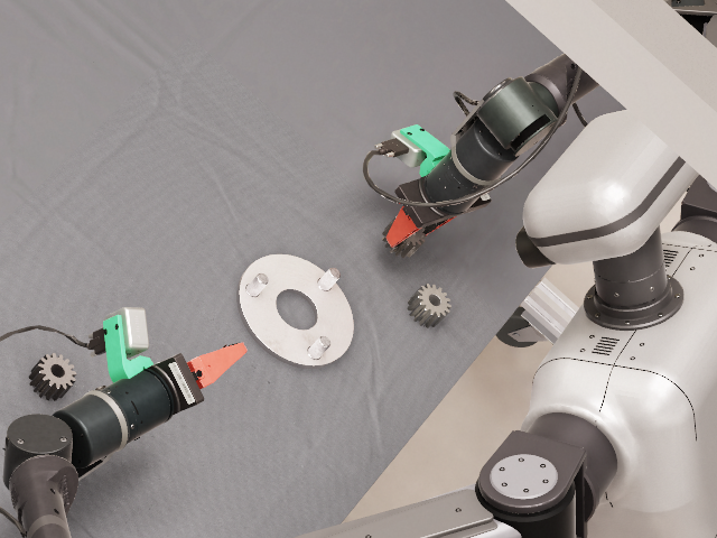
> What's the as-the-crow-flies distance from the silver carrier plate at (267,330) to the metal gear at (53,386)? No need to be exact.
0.3 m
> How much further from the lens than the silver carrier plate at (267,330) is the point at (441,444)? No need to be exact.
1.3 m
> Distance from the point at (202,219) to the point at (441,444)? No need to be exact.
1.3 m
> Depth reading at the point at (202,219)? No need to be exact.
3.7 m
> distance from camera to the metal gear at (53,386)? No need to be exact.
3.4 m
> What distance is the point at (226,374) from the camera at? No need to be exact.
3.6 m
